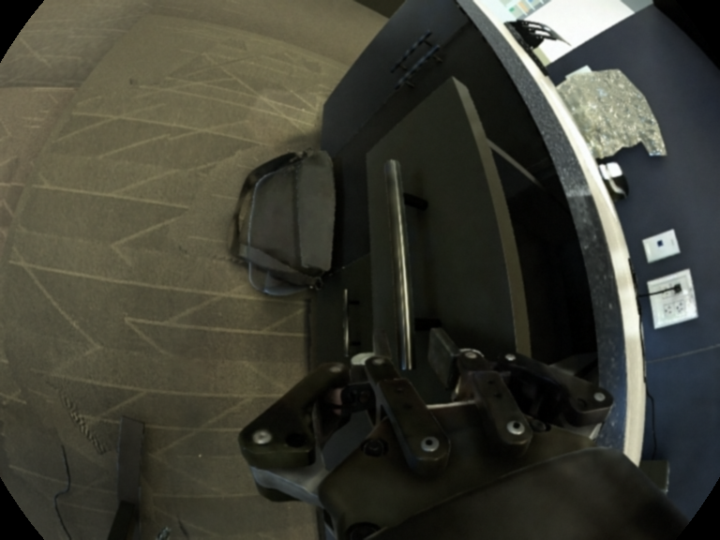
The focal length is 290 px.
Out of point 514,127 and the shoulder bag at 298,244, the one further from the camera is the shoulder bag at 298,244.
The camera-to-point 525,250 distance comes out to 42.8 centimetres.
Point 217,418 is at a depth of 69.5 centimetres.
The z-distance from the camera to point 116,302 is 62.0 centimetres.
